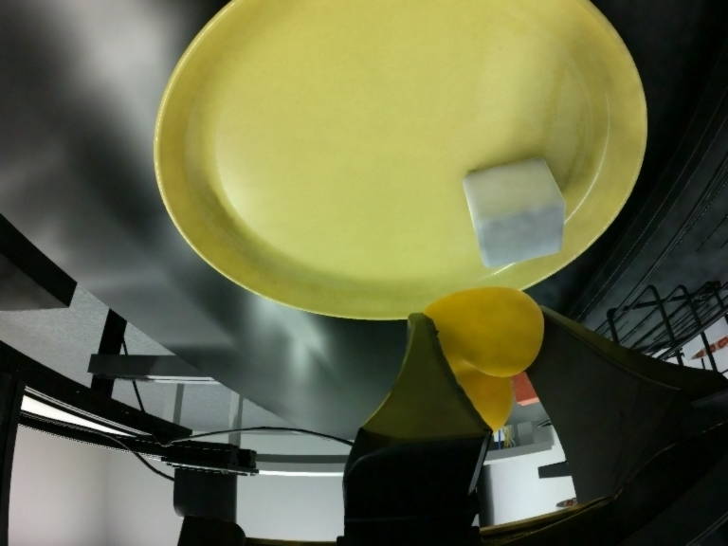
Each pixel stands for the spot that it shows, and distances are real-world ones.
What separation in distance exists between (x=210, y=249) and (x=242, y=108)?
0.07m

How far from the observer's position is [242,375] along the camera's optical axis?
0.38 metres

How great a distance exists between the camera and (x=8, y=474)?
184mm

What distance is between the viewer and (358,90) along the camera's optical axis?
0.356 feet

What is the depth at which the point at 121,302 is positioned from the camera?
236mm

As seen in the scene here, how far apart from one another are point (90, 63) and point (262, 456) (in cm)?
142.5

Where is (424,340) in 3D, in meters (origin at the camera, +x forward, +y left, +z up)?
(0.095, -0.016, -0.018)

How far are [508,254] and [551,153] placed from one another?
0.04 m

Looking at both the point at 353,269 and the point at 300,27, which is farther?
the point at 353,269

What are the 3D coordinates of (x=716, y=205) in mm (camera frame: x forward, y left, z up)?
(141, -198, 38)

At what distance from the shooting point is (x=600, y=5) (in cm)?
8.0

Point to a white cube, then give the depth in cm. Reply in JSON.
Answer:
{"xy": [509, 192], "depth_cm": 12.6}

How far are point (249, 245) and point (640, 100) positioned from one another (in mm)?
171

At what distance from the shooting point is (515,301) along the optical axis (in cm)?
10.1

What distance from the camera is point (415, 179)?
0.14 m

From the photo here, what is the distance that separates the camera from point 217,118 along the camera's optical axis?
11.4cm

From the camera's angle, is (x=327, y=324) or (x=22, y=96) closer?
(x=22, y=96)

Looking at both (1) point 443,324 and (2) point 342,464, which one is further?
(2) point 342,464
